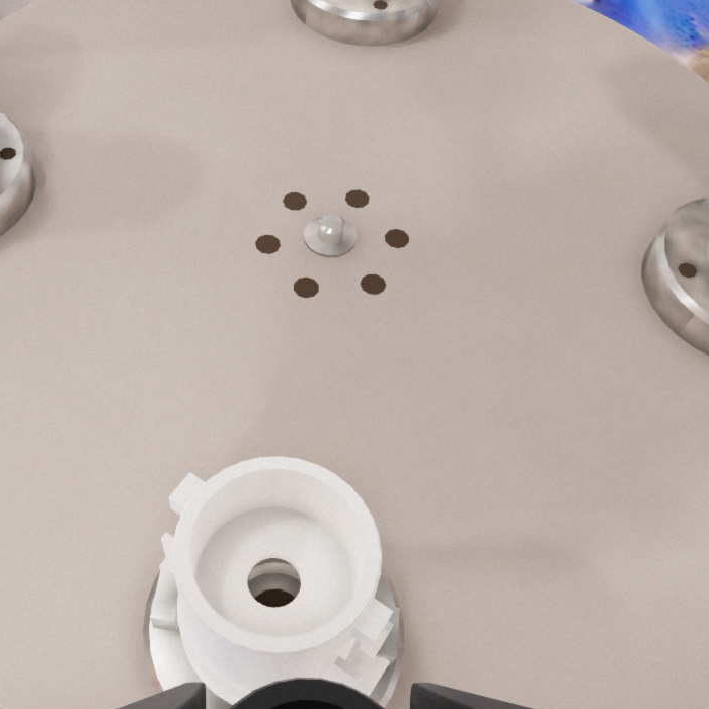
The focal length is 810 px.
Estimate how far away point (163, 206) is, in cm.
24.9
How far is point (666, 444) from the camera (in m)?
0.21
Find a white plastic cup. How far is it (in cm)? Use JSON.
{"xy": [312, 539], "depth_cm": 15.3}
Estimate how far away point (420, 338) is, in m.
0.22
